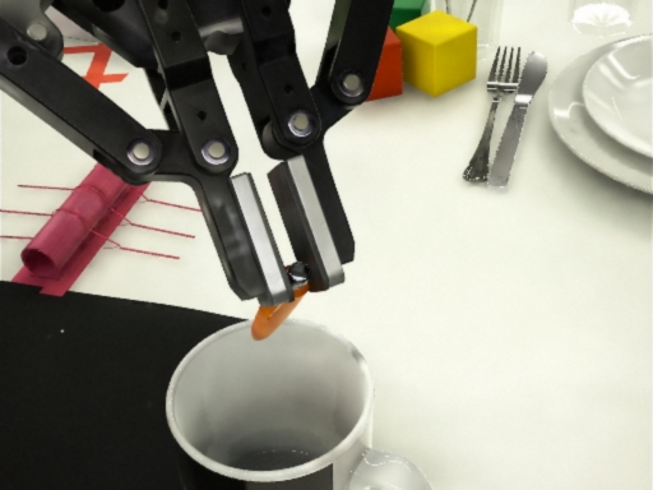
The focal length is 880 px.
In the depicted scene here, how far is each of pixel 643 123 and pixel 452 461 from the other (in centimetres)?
33.7

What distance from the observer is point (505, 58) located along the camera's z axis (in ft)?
2.593

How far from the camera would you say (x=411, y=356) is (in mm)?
518

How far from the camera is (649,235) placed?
58.6 centimetres

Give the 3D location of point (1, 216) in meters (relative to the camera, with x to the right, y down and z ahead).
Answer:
(-0.245, -0.022, 0.662)

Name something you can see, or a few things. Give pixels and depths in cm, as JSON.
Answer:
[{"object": "silver knife", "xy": [538, 73], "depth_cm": 76.0}, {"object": "yellow cube", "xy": [440, 40], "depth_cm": 71.9}, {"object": "silver fork", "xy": [480, 171], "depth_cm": 65.2}]

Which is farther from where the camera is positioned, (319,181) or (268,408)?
(268,408)

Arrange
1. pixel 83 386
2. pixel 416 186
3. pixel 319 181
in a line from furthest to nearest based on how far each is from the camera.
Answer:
pixel 416 186
pixel 83 386
pixel 319 181

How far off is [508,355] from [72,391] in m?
0.256

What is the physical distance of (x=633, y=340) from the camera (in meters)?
0.514

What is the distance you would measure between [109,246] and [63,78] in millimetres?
415

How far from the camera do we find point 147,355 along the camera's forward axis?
53.3 cm

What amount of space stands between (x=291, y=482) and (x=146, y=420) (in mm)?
176

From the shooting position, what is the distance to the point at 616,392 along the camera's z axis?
19.10 inches

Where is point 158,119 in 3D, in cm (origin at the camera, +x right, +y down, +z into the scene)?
(-14.4, -10.8, 75.5)

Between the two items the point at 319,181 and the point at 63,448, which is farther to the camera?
the point at 63,448

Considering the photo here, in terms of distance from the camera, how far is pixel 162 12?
22.3cm

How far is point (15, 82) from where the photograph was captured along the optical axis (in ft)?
0.712
